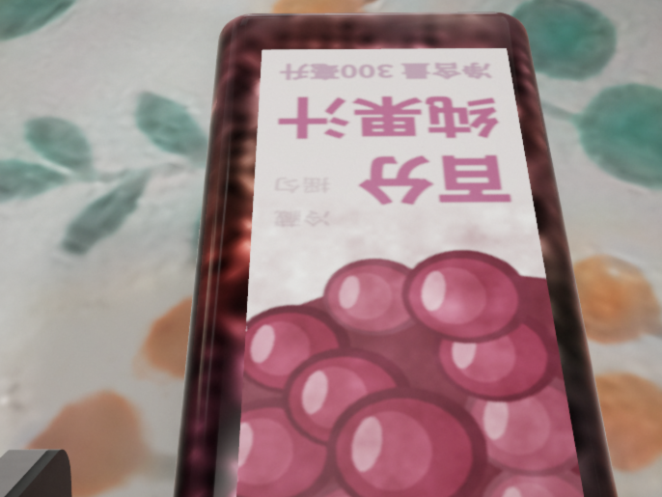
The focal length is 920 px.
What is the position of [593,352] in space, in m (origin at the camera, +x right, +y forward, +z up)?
(0.053, 0.185, -0.021)

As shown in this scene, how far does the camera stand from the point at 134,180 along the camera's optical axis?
8.42 inches

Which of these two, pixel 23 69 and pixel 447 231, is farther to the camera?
pixel 23 69

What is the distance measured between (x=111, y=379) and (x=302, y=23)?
79mm

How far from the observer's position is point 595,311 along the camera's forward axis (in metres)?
0.191

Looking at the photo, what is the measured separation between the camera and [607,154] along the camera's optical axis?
0.218m

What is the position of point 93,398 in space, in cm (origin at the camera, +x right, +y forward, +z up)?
(-4.7, 18.0, -2.9)

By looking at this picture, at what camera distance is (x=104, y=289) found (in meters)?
0.195

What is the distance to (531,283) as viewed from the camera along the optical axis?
4.95 inches

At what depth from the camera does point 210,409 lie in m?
0.115

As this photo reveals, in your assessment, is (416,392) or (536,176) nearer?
(416,392)

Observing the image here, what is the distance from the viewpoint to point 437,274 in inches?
4.98

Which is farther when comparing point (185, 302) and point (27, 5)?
point (27, 5)

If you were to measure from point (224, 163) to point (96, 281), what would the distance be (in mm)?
69

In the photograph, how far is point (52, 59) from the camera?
239mm

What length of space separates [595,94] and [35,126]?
13.8 cm

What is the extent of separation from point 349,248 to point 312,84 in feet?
0.111

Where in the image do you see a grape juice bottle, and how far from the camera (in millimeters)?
(399, 486), 108 millimeters
